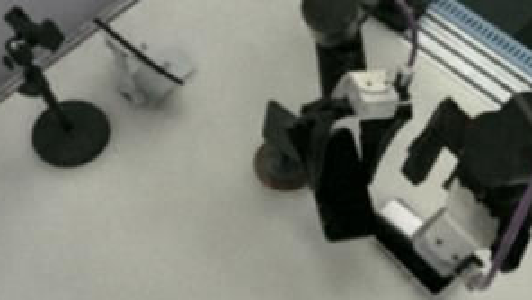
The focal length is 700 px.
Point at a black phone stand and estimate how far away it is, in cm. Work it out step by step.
Pixel: (78, 121)
Endpoints: (9, 11), (85, 163)
Size in pixels = √((85 - 9)² + (163 - 11)²) = 170 px
Real size ≈ 23.1 cm
Distance = focal length · real size / size in pixels = 700 · 23.1 / 170 = 95.1 cm
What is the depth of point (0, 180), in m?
1.029
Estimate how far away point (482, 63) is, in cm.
113.3
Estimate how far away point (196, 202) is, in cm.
101.8
